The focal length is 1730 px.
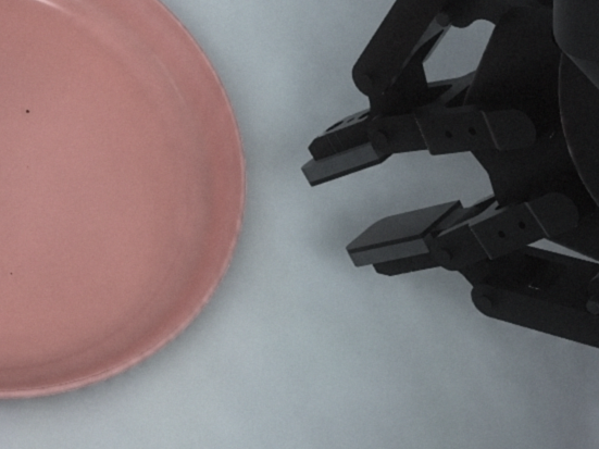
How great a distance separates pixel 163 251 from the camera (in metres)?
0.658

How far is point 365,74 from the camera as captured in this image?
511 mm

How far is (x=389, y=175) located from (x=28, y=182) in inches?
6.03

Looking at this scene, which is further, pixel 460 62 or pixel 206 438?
pixel 460 62

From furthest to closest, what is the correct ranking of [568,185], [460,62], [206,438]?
1. [460,62]
2. [206,438]
3. [568,185]

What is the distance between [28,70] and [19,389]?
14.5 cm

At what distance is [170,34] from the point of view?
2.253 ft

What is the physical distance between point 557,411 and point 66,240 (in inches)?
8.13

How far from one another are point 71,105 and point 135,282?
0.078m

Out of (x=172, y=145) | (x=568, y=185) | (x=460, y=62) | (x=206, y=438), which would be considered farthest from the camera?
(x=460, y=62)

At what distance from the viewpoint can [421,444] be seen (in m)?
0.663

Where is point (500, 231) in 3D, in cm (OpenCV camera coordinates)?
(5.9, 0.2, 50.6)

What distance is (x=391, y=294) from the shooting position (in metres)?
0.690

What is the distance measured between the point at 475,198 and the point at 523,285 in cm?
20.6

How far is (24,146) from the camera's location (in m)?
0.660

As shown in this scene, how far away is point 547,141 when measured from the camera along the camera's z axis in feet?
1.585

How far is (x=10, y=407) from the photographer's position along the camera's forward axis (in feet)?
2.014

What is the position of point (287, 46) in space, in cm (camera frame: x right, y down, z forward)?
(-0.5, -7.5, 73.0)

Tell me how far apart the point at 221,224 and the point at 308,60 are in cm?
10.5

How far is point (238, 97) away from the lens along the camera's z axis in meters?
0.709

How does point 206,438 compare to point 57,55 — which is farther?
point 57,55

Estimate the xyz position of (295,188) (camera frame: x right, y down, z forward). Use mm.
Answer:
(-2, -14, 698)
